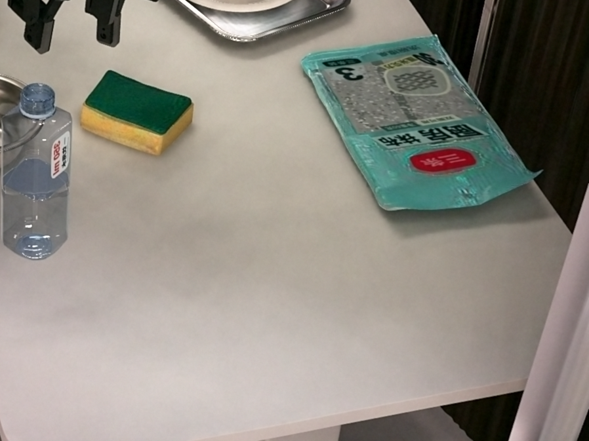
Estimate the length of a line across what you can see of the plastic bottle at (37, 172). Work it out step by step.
Real size ≈ 6.2 cm
Edges: (1, 172), (70, 172)
Size in pixels = 70 - 1 = 69 px
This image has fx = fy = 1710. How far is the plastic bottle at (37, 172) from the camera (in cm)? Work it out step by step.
Distance from the camera = focal length · real size / size in pixels = 1710 · 6.2 / 69 = 153.7 cm
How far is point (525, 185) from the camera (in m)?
1.75
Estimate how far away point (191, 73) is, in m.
1.84
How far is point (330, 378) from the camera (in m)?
1.51
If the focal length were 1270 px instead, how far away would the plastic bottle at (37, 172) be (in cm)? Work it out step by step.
Distance from the camera = focal length · real size / size in pixels = 1270 · 6.2 / 69 = 114.1 cm
